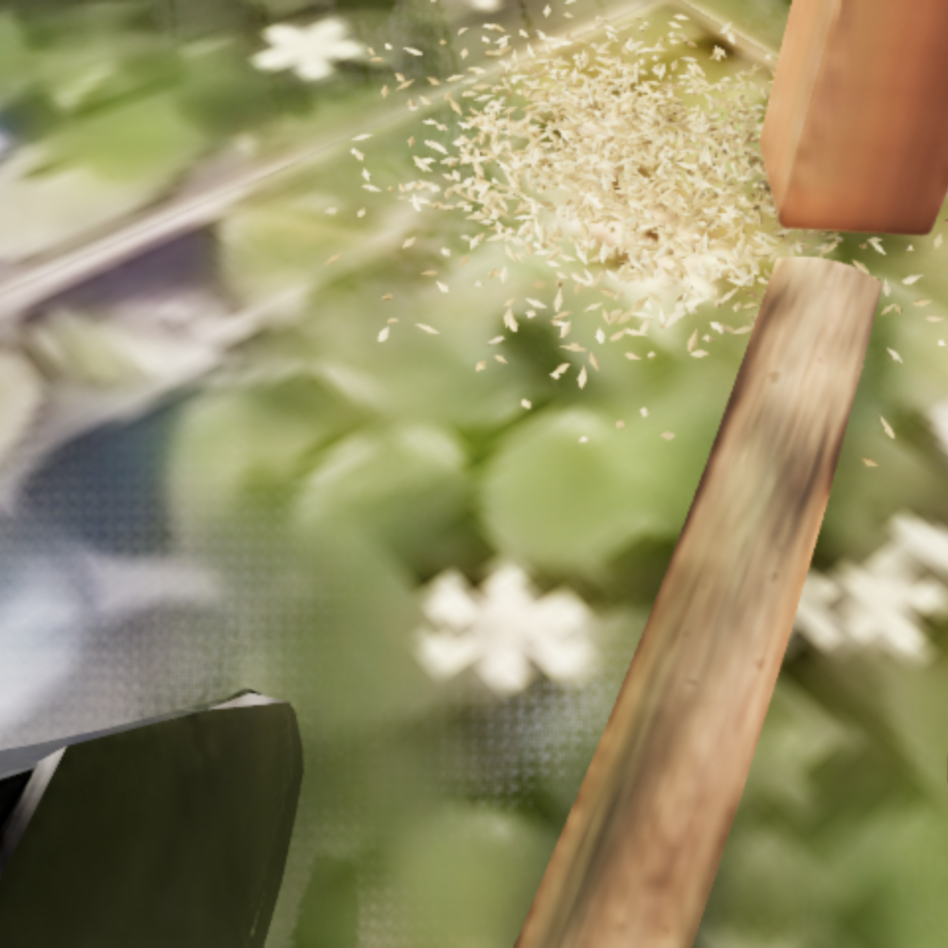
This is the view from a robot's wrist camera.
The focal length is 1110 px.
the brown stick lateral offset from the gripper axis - Right: 0.014 metres
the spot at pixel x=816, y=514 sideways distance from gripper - Right: 0.031 metres
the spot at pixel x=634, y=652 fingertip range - 0.030 metres
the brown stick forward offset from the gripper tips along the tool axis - 0.025 metres
